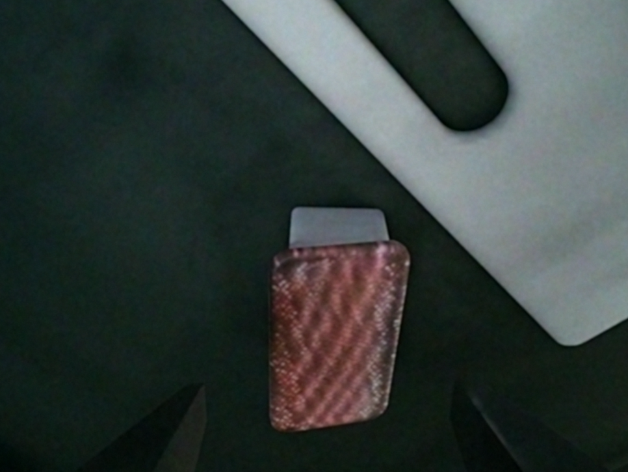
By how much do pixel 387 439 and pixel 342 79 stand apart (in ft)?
0.561

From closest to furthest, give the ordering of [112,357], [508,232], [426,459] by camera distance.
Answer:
[508,232] → [112,357] → [426,459]

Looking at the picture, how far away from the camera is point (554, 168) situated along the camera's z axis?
0.542ft

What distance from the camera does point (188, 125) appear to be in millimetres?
167

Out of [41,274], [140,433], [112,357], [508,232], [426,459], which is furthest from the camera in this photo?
[426,459]

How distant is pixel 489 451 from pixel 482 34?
4.13 inches

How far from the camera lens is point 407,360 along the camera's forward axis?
0.221 metres

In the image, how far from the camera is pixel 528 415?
11.0 centimetres

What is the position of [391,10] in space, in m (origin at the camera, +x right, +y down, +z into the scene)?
(0.021, -0.062, 0.149)

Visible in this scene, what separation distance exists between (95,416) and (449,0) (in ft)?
0.717

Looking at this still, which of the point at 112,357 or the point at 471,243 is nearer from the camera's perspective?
the point at 471,243

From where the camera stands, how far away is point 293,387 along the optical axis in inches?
7.00

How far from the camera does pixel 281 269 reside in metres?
0.151

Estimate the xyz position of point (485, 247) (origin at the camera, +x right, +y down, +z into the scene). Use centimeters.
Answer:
(5.8, 0.4, 18.1)

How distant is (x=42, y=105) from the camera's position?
0.164 meters

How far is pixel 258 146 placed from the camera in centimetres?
17.1

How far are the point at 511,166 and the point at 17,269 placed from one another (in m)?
0.175

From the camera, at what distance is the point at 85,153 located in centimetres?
17.2

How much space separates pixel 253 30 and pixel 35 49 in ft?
0.211

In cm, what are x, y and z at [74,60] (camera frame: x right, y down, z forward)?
(-6.9, -5.1, 15.6)

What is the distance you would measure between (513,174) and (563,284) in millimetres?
50

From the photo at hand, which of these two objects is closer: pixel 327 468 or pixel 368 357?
pixel 368 357

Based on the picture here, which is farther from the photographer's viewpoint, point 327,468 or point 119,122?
point 327,468
